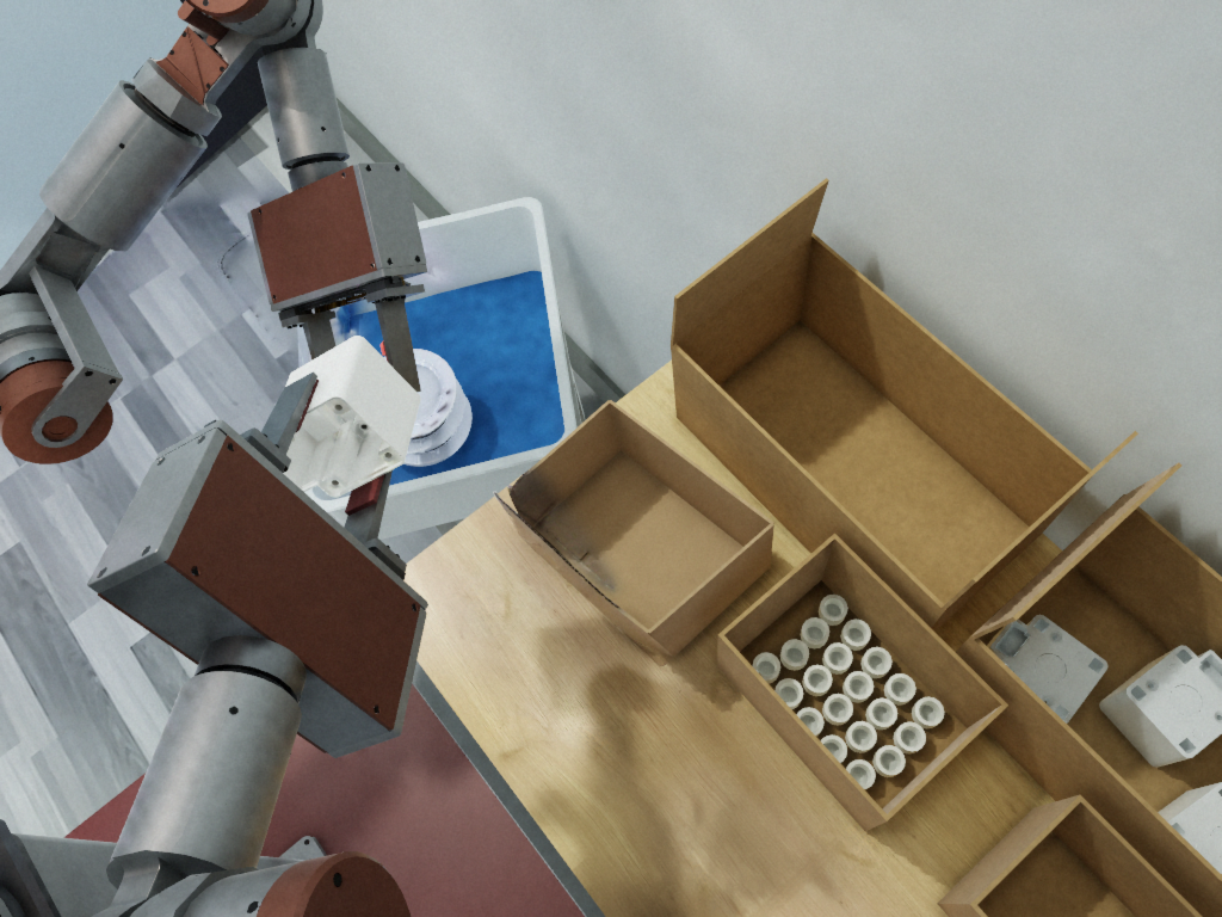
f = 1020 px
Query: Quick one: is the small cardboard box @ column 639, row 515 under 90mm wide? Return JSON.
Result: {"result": false}
